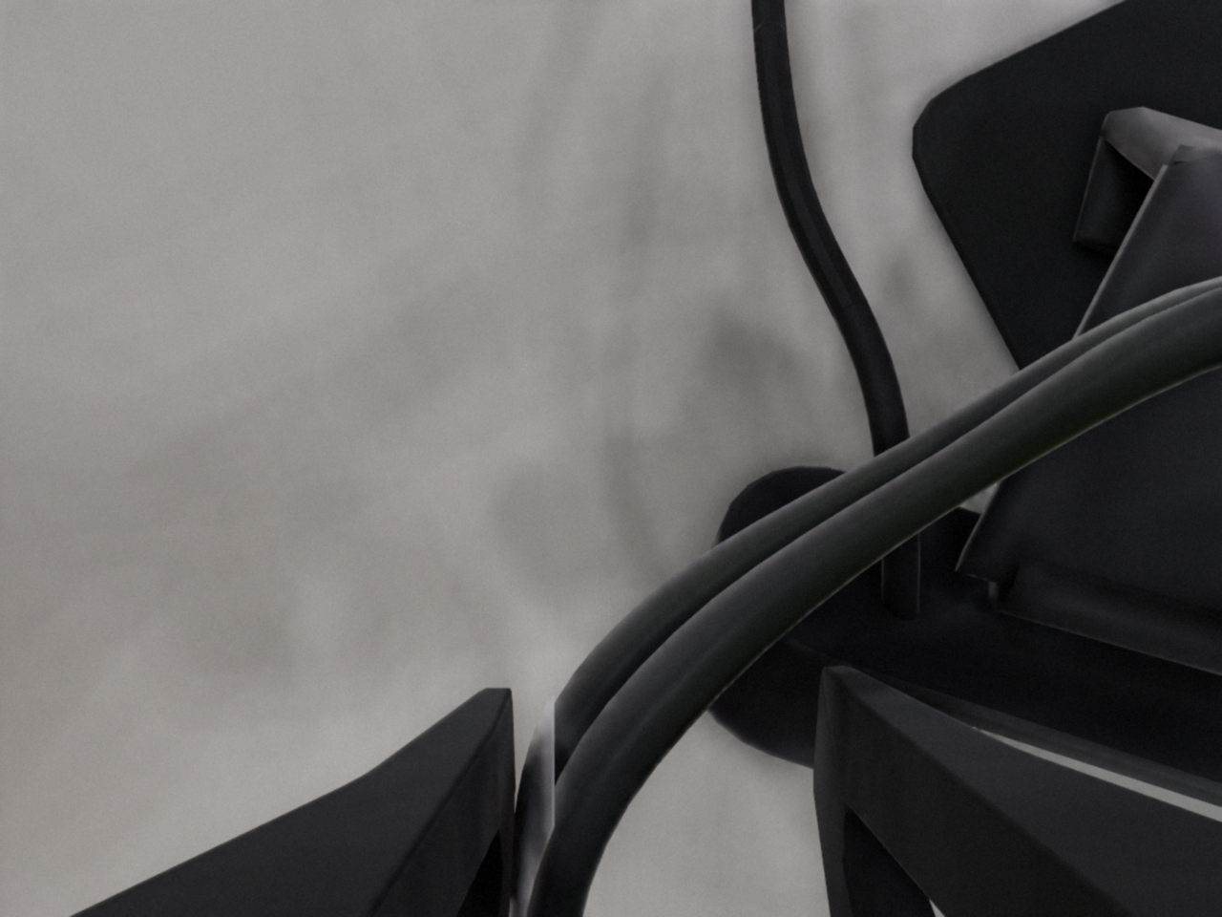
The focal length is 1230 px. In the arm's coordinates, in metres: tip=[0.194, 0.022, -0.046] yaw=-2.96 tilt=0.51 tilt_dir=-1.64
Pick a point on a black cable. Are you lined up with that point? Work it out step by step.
Black cable: pixel (842, 292)
Going straight down, the gripper lands at: (615, 705)
Offset right in the picture: about 0.019 m
Offset up in the picture: about 0.045 m
Picture right, in the arm's axes = (cos(yaw), sin(yaw)) = (cos(-2.96), sin(-2.96)) = (-0.984, -0.181)
Picture up, in the arm's axes = (-sin(yaw), cos(yaw)) = (0.181, -0.984)
Move = offset right * picture right + offset up * picture up = 0.019 * (-0.984, -0.181) + 0.045 * (0.181, -0.984) = (-0.011, -0.048) m
New position = tip + move = (0.194, 0.022) + (-0.011, -0.048) = (0.183, -0.026) m
Distance to move = sqrt((-0.011)^2 + (-0.048)^2) = 0.049 m
Lined up (within 0.02 m)? 0.049 >= 0.02, so no
